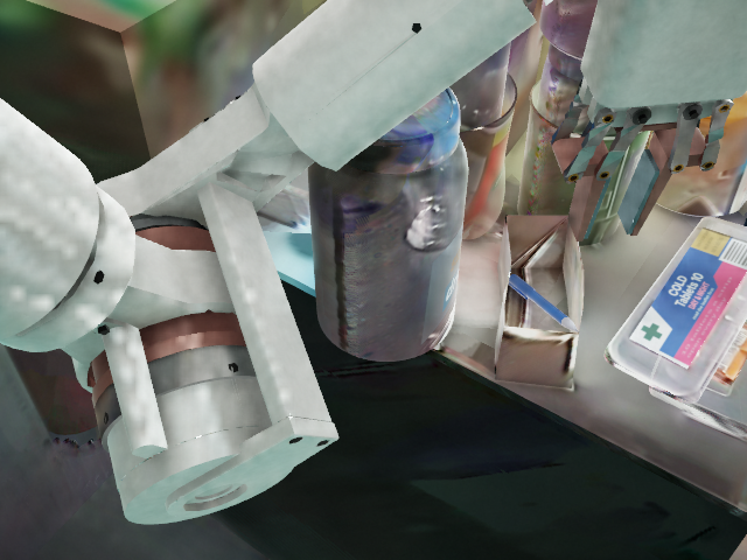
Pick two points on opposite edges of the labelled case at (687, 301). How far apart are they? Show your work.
True size ≈ 8.1 cm
Edges: (654, 281), (738, 331)
Apparent size = √((738 - 654)² + (331 - 281)²) = 98 px
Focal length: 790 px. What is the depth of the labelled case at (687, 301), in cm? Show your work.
Depth = focal length × true size / apparent size = 790 × 8.1 / 98 = 65.3 cm
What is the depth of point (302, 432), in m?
0.27
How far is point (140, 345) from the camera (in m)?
0.28
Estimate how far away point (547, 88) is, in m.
0.70
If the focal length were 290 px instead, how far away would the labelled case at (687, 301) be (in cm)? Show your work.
Depth = focal length × true size / apparent size = 290 × 8.1 / 98 = 24.0 cm
